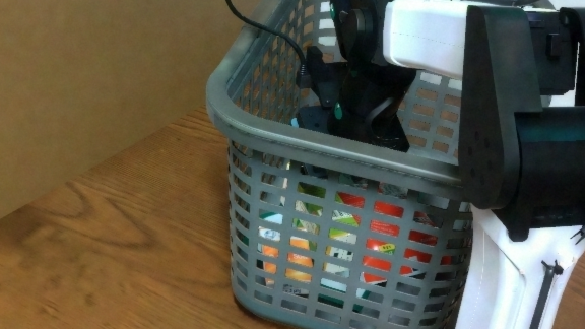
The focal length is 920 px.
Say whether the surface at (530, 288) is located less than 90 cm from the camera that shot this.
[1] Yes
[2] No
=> 1
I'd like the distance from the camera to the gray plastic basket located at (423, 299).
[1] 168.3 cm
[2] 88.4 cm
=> 2
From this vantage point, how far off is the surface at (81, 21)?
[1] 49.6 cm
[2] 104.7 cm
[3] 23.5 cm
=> 2
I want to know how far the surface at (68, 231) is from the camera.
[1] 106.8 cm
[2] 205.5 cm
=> 1
